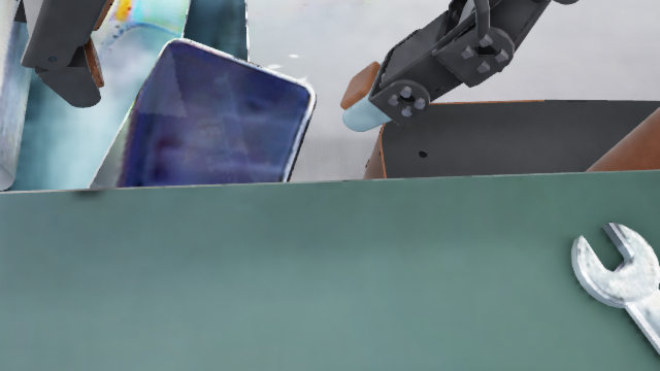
From where this photo was taken, how far away is the silver wrench seen at (631, 275)? Use m. Round it. Reply in plain English. -> The camera is 0.13 metres from the silver wrench seen at (631, 275).
Estimate the true distance between the spot at pixel (570, 90) and the silver wrench seen at (631, 275). Use m. Round it. Reply in plain English. -> ~1.17 metres
The spot at pixel (419, 160) vs the spot at pixel (549, 244), which is nearer the lens? Reply in plain English. -> Going with the spot at pixel (549, 244).
Range to the spot at pixel (71, 139)? Use m. Round it. Reply in plain English. -> Approximately 0.22 metres.
How much is the distance from the spot at pixel (235, 1) to the spot at pixel (71, 139)? Use m. Round it. Reply in plain English. -> My estimate is 0.10 metres.
Estimate how far from the lens the spot at pixel (31, 281) is. Use m. Round it. Reply in plain English. -> 0.12 metres from the camera.
Is it more than 2 metres from the camera to the spot at pixel (570, 90)? -> no
Depth to the spot at pixel (149, 22), please. Use m. Round it. Reply in plain English. -> 0.25 metres from the camera.
